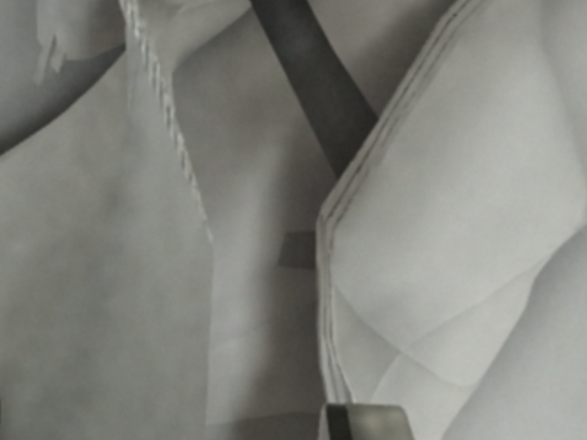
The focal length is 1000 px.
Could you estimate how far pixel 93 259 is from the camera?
0.239 feet

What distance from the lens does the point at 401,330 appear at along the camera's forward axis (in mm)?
120

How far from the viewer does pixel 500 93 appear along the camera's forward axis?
108mm

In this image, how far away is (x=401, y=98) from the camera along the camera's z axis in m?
0.106

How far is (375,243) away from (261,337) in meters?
0.033

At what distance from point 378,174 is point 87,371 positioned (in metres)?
0.049

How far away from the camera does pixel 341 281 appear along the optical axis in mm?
114

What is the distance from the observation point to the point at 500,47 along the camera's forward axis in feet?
0.342

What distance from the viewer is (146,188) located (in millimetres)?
71

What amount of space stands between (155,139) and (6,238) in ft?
0.124

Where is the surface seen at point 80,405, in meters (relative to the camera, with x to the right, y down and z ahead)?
(-0.014, 0.012, 0.067)

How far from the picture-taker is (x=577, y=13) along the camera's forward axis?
0.101 m

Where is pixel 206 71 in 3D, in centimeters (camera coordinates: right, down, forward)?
(-1.0, -1.8, 11.9)

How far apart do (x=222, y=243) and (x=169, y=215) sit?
0.208 ft

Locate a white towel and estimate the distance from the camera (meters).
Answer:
[43,242], 0.092 meters
